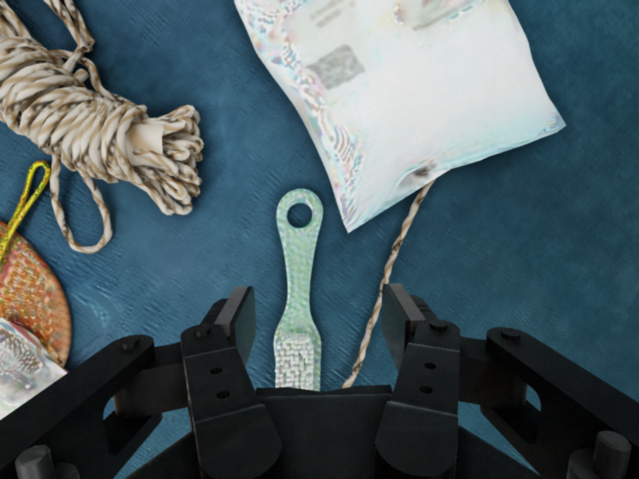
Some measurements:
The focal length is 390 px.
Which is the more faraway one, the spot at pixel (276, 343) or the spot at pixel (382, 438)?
the spot at pixel (276, 343)
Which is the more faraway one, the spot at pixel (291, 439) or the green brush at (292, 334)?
the green brush at (292, 334)
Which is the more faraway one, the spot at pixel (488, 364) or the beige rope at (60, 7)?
the beige rope at (60, 7)
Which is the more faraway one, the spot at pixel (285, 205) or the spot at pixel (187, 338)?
the spot at pixel (285, 205)
